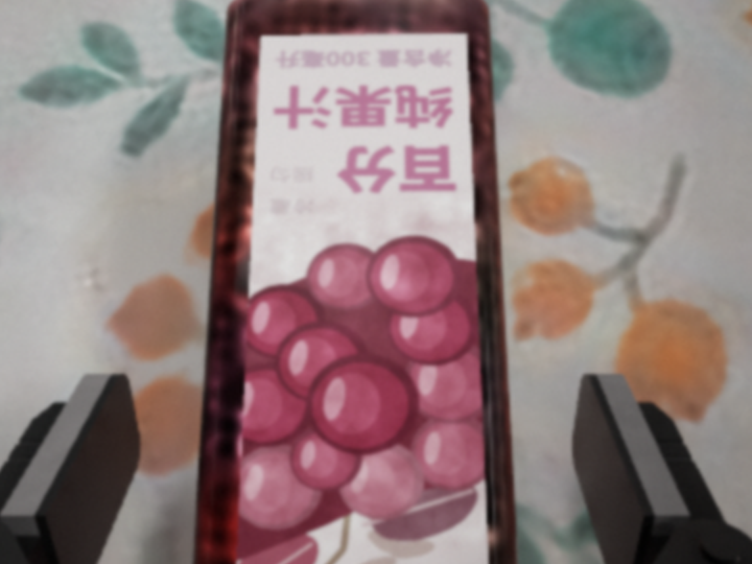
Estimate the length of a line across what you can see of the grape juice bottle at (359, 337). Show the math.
True span ~ 5.3 cm
Edges: (207, 329), (507, 346)
Span in the image = sqrt((507 - 207)**2 + (346 - 329)**2) = 300 px
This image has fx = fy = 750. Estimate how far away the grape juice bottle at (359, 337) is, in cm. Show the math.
Distance from the camera = focal length * true span / span in the image = 750 * 5.3 / 300 = 13.2 cm
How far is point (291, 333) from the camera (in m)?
0.13
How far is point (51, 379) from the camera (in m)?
0.19
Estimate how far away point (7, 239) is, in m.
0.20
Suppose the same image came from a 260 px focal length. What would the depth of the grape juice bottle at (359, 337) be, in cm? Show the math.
Distance from the camera = focal length * true span / span in the image = 260 * 5.3 / 300 = 4.6 cm
